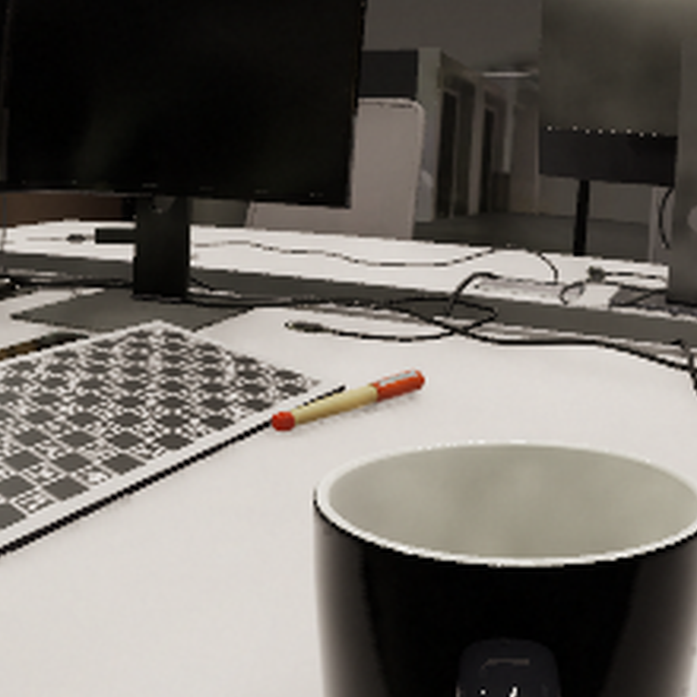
Give the depth of point (x=121, y=242) relative to the camera. Give it in cm. Leave out the unit.
Answer:
143.1
Tell me how far into the scene the black cup at (x=521, y=565) sits, measured from the camera. Give it in cm. Leave out the unit.
Answer:
10.1
Looking at this photo, what's the depth of point (x=324, y=4)? Give it in cm. Leave out the unit.
Answer:
55.2
Distance from the black cup at (x=521, y=565) to the checkered calibration board at (x=131, y=413)? Give it in cm. Leave out the unit.
Answer:
36.7
